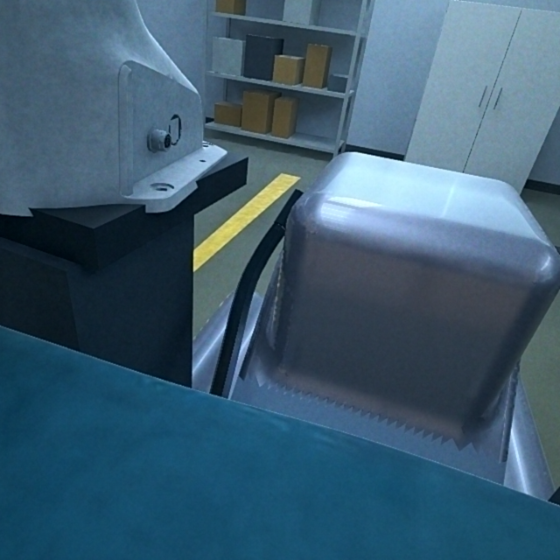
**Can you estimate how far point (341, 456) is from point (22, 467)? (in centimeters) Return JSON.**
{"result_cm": 11.0}

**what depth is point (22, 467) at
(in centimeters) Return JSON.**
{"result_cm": 13.4}

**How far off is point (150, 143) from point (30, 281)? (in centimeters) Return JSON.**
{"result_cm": 11.8}

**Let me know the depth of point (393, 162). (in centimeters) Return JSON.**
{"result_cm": 42.7}

